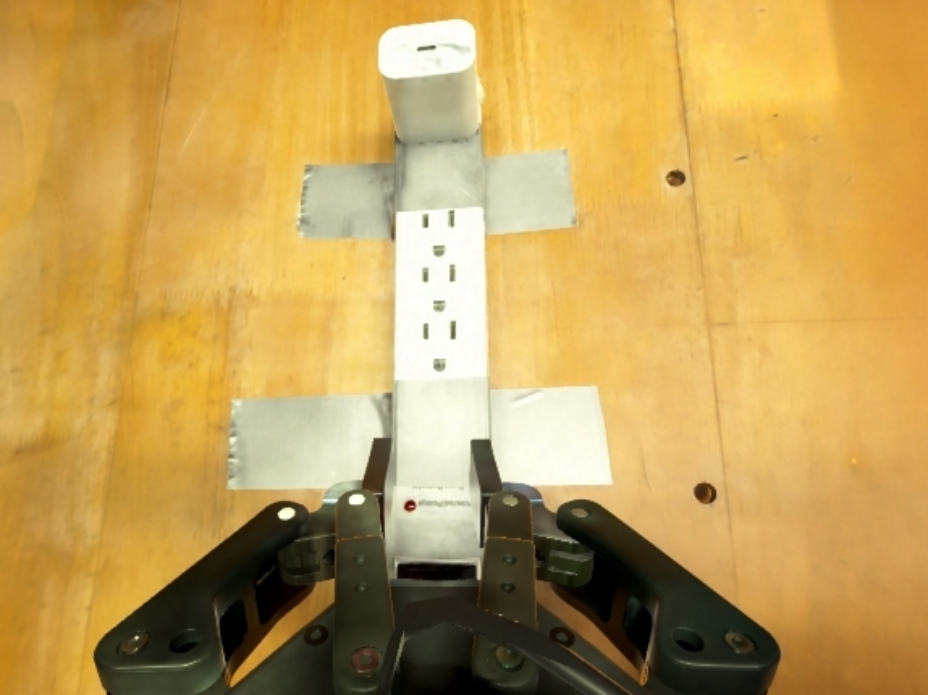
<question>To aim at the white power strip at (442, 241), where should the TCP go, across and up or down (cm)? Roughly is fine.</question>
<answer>Right: 1 cm, then up: 7 cm</answer>
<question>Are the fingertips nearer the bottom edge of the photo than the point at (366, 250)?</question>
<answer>Yes</answer>
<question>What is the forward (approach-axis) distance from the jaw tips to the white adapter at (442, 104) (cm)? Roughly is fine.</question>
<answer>~10 cm</answer>
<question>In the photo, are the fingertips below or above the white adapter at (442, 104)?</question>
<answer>Below</answer>
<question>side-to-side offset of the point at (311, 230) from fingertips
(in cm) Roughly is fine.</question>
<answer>Left: 7 cm</answer>
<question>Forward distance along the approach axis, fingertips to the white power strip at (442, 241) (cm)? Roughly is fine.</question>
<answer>~9 cm</answer>
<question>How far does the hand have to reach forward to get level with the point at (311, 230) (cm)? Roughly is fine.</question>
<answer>~13 cm</answer>
